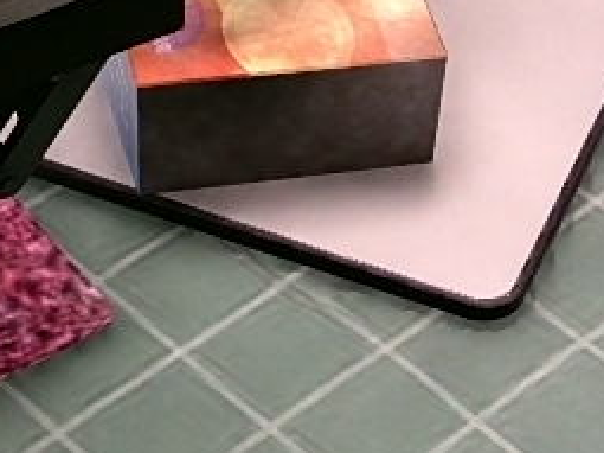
[request] I'm trying to tell which is farther from the camera, the spot at (403, 352) or the spot at (3, 46).
[reply] The spot at (403, 352)
[request] What's the depth of the spot at (477, 413) in this frame? Round it.
[reply] Approximately 74 cm
[request] Along the viewing direction, how far away is the spot at (285, 93)? Round it.
[reply] Approximately 77 cm
[request] how far the spot at (3, 46) from the spot at (138, 145)
Round it.
[reply] Approximately 18 cm
